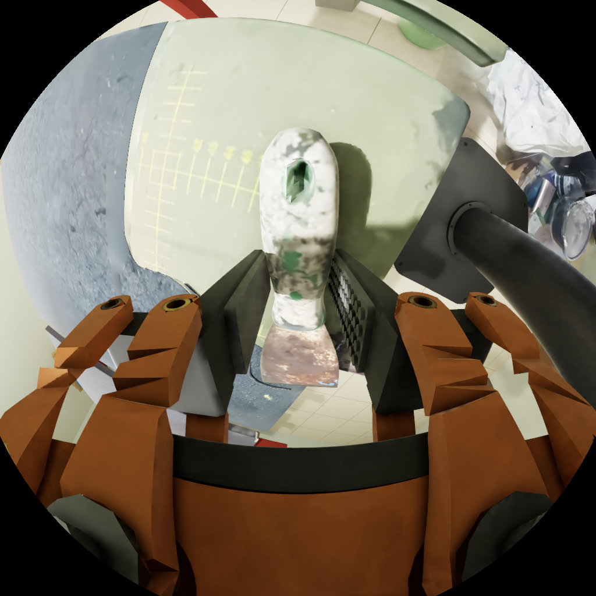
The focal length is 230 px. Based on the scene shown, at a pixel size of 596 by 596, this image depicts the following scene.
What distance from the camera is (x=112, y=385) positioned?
1.010 ft

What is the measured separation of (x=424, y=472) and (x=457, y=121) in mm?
143

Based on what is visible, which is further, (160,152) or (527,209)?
(527,209)

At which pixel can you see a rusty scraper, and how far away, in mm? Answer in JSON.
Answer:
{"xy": [299, 178], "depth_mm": 77}

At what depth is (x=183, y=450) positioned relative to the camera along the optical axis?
0.70 inches

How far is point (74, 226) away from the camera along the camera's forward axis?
12.4 centimetres

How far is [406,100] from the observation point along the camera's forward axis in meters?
0.07

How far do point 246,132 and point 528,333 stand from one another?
0.428 feet

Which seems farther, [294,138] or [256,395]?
[256,395]

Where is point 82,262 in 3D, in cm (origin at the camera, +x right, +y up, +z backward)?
(-20.8, 3.4, -14.6)

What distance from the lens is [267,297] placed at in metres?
0.10

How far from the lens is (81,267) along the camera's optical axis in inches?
5.87

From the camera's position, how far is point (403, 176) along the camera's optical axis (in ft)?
0.32

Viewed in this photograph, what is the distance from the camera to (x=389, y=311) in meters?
0.05

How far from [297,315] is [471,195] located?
0.66 meters

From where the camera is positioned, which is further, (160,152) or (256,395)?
(256,395)

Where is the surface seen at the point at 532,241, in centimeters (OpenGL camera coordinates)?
(46.8, 11.3, -26.7)

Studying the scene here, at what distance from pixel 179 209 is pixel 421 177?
0.14 meters
